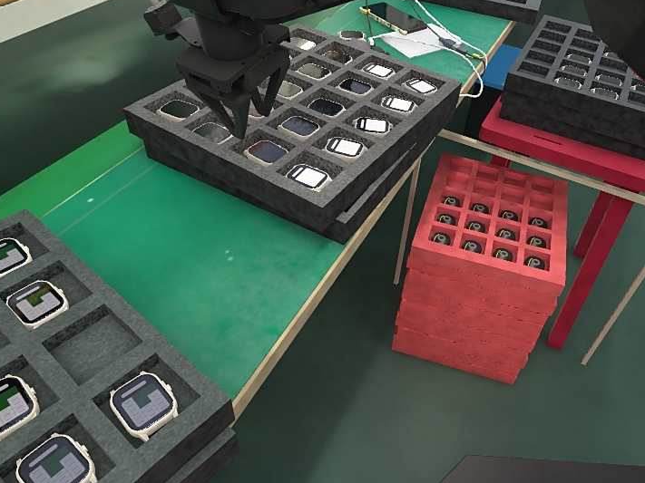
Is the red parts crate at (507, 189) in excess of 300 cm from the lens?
no
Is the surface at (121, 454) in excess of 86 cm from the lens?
no
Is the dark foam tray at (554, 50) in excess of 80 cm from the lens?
yes
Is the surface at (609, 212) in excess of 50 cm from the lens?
yes
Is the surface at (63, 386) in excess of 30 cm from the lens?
yes
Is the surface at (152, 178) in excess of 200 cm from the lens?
no
